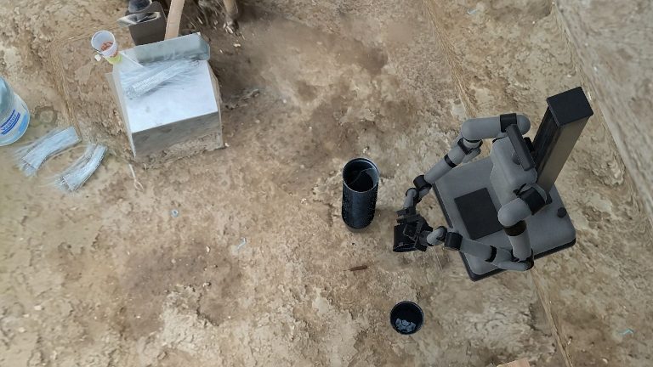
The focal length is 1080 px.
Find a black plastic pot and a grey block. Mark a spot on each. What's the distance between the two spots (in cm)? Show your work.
Black plastic pot: pixel (405, 313), depth ≈ 467.6 cm
Grey block: pixel (184, 104), depth ≈ 463.3 cm
Offset in the image plane ≈ 130.8 cm
Depth offset = 467.6 − 463.3 = 4.3 cm
Straight-line distance = √(offset in the image plane² + depth offset²) = √(130.8² + 4.3²) = 130.9 cm
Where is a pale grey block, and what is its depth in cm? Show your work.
Pixel: (195, 50)
Edges: (134, 51), (209, 47)
Size in pixels = √((209 − 134)² + (51 − 47)²) = 75 px
True size ≈ 32.8 cm
Depth = focal length × true size ÷ size in pixels = 1080 × 32.8 ÷ 75 = 472.3 cm
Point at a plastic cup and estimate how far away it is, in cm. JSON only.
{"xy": [107, 51], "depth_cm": 452.5}
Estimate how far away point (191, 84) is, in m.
4.662
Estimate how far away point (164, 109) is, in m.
4.631
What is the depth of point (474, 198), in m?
4.610
